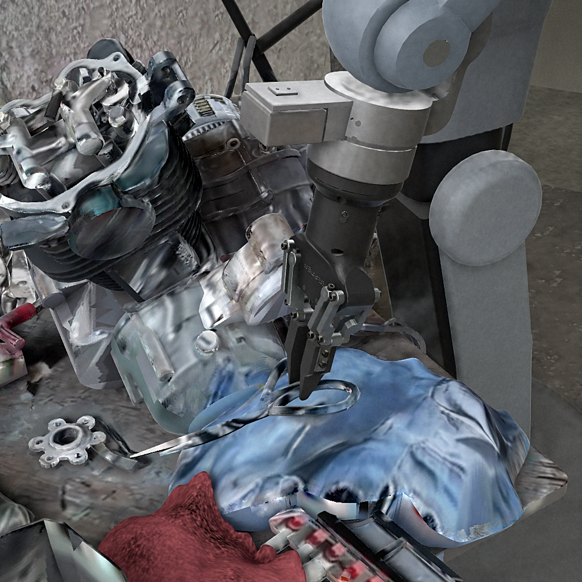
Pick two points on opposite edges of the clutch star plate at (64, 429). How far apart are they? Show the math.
Physical size ≈ 6.9 cm
Opposite edges: (39, 461), (95, 422)
Apparent size = √((95 − 39)² + (461 − 422)²) = 68 px
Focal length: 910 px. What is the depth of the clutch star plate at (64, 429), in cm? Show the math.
Distance = focal length × physical size / apparent size = 910 × 6.9 / 68 = 92.3 cm
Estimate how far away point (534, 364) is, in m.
2.165
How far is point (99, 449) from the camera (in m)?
0.879
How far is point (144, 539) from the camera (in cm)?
75.1
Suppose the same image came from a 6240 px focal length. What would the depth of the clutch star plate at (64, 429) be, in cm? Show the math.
Distance = focal length × physical size / apparent size = 6240 × 6.9 / 68 = 633.2 cm
